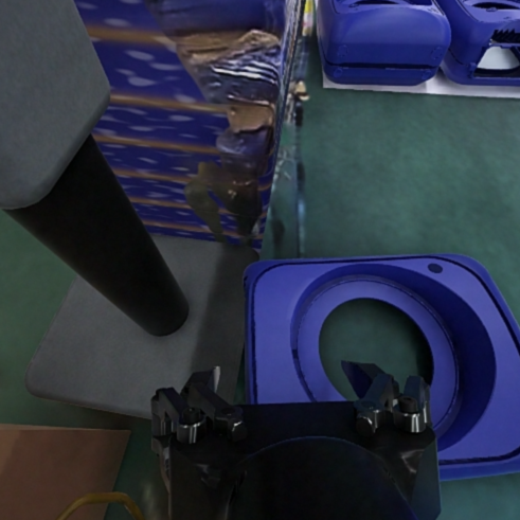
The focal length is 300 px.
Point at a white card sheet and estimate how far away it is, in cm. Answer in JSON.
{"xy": [427, 87], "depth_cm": 46.1}
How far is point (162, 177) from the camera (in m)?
0.782
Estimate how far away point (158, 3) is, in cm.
51.1
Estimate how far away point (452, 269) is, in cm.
24.7
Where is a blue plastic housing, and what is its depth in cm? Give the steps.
Location: (410, 52)
Edges: (316, 22), (448, 22)
Span in pixels = 448 - 316 = 132 px
Real span ≈ 18.9 cm
Distance = focal length * real span / span in pixels = 300 * 18.9 / 132 = 43.0 cm
